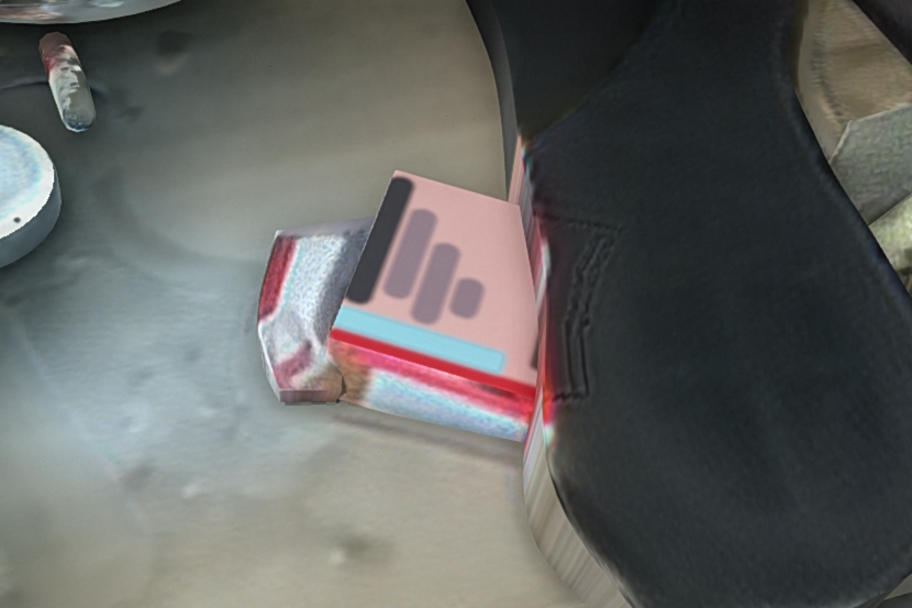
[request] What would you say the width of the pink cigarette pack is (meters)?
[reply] 0.049
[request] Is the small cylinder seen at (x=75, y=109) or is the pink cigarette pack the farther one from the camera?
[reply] small cylinder
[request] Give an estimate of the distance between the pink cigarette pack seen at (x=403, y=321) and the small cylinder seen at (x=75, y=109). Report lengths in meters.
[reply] 0.093
